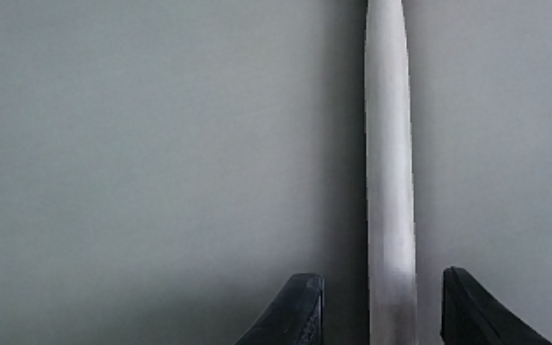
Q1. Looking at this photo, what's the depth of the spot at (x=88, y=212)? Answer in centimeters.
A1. 15.8 cm

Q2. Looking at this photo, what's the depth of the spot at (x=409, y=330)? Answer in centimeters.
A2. 12.0 cm

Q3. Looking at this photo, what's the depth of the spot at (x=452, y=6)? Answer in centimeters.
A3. 14.3 cm

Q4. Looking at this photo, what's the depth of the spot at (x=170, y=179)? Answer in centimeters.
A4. 15.4 cm

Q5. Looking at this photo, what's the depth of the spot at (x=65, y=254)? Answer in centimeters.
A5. 15.7 cm

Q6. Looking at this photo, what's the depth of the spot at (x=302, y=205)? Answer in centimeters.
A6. 14.4 cm

